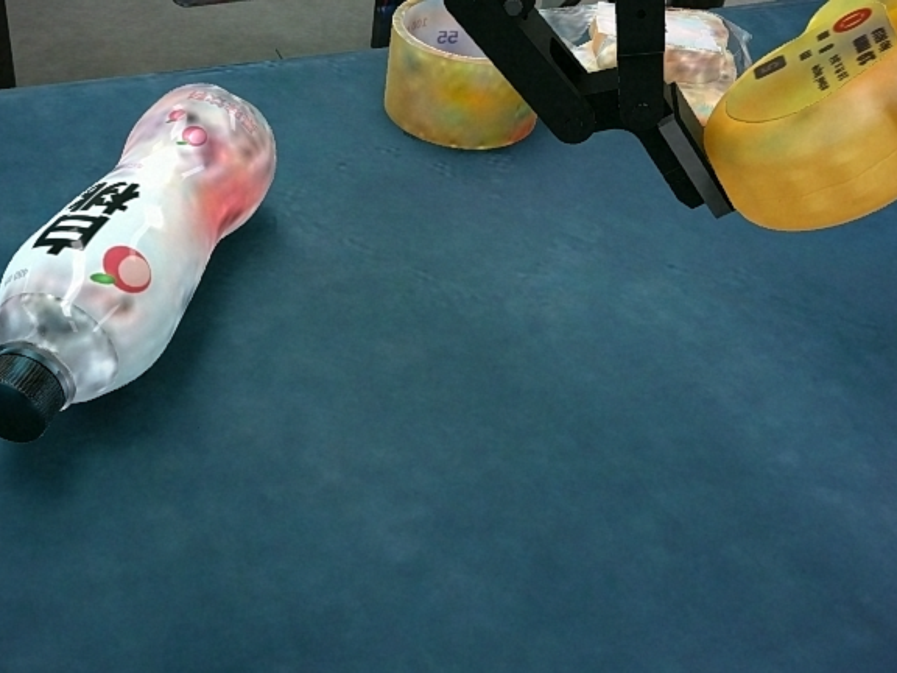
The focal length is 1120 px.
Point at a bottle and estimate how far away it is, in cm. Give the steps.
Pixel: (109, 320)
Opposite edges: (73, 200), (197, 283)
Span in pixels = √((197 - 73)² + (283 - 200)²) = 149 px
Actual span ≈ 5.9 cm
Depth = focal length × actual span / span in pixels = 1120 × 5.9 / 149 = 44.3 cm
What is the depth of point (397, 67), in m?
0.619
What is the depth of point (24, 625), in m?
0.365
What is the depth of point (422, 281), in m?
0.528
